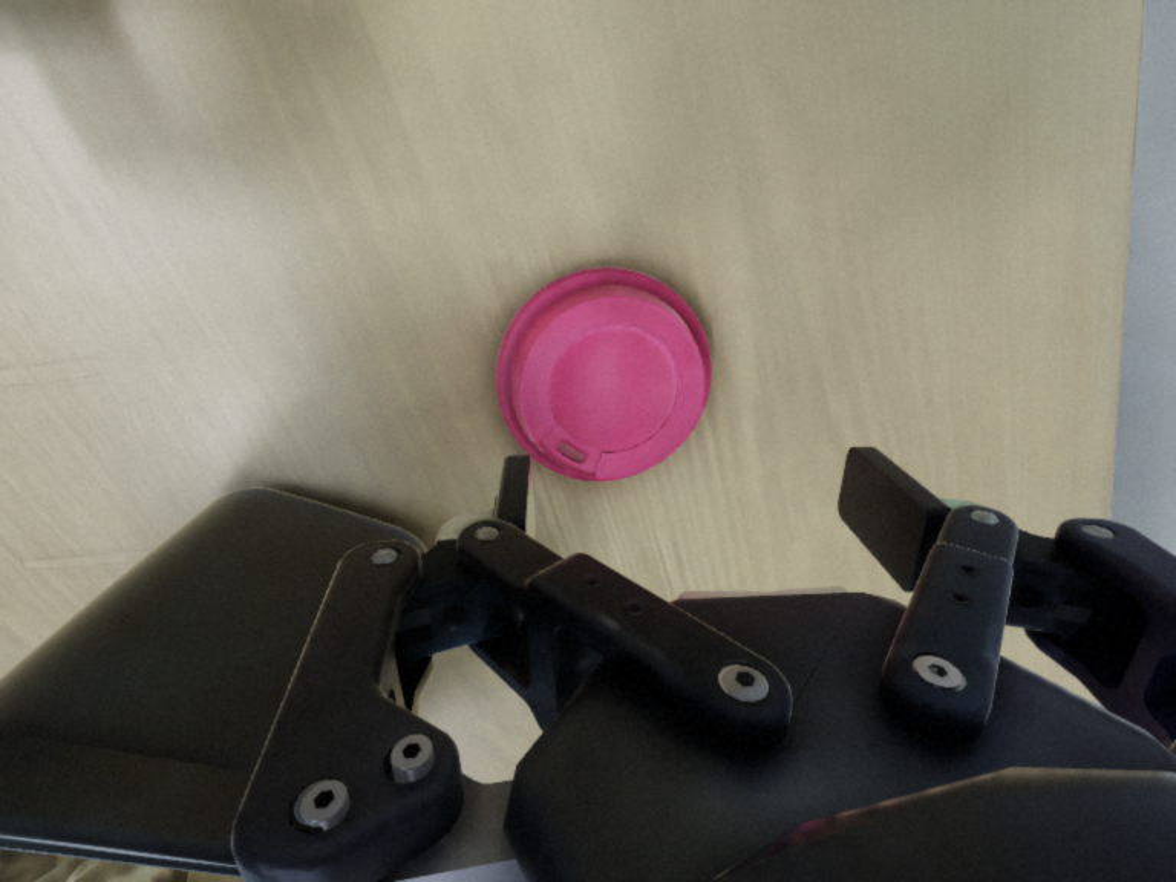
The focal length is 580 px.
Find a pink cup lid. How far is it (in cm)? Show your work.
Location: (640, 375)
Opposite edges: (525, 451), (679, 297)
Apparent size = √((679 − 525)² + (451 − 297)²) = 218 px
Physical size ≈ 9.4 cm
Depth = focal length × physical size / apparent size = 580 × 9.4 / 218 = 25.0 cm
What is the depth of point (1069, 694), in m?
0.078
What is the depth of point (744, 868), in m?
0.041
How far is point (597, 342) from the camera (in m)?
0.231
